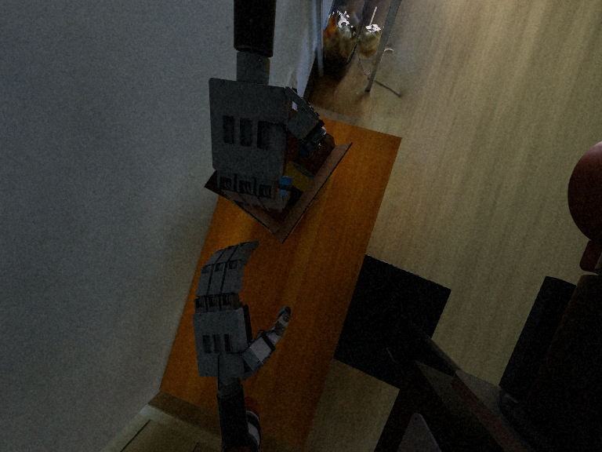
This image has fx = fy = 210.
Q: Guess how far pixel [349, 337] is from the lens. Give it in cm.
A: The distance from the camera to pixel [349, 337] is 101.0 centimeters.
Q: Pixel [491, 436] or pixel [371, 344], which one's closer?
A: Looking at pixel [371, 344] and pixel [491, 436], the camera sits closer to pixel [491, 436].
Q: If you stretched a string from pixel [408, 287] straight to pixel [491, 436], how long would it be? Give it in cm.
A: Taking depth into account, pixel [408, 287] and pixel [491, 436] are 82.2 centimeters apart.
Q: Give me the depth of pixel [595, 425]. Give it in cm.
A: The camera sees pixel [595, 425] at a depth of 15.3 centimeters.
Q: depth from camera for pixel [549, 377]
Give it in cm.
A: By my estimate, pixel [549, 377] is 19.0 centimeters from the camera.
